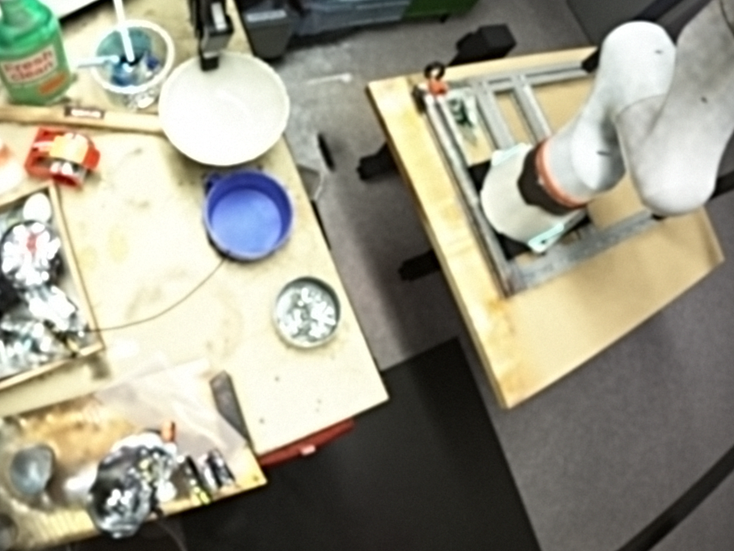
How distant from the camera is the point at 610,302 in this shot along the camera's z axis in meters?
0.953

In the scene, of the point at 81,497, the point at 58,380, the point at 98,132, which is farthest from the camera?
the point at 98,132

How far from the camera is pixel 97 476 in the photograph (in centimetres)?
48.4

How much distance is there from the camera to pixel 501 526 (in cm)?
164.5

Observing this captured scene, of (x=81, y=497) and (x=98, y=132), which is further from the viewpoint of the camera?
(x=98, y=132)

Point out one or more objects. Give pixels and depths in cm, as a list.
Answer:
- translucent whitish sheet [155, 407]: 54.8 cm
- red tape dispenser [70, 157]: 53.9 cm
- white bowl [251, 113]: 59.6 cm
- blue container [244, 216]: 64.8 cm
- wooden handle [10, 112]: 55.8 cm
- green spray bottle [32, 58]: 49.3 cm

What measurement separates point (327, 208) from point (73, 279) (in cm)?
117.1

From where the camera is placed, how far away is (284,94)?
1.859ft

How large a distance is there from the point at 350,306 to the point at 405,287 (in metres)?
1.062

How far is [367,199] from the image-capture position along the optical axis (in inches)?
68.69

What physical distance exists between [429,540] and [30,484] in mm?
1395

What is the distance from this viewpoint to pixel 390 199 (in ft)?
5.812

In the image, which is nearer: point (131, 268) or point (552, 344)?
point (131, 268)

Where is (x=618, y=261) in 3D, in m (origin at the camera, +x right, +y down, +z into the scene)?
(0.503, -0.024, 0.982)

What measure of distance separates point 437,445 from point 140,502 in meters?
1.282

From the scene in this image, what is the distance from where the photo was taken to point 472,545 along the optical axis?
159.9cm

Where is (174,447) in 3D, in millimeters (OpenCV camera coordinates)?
(-211, 191, 540)

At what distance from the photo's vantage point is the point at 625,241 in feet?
3.281
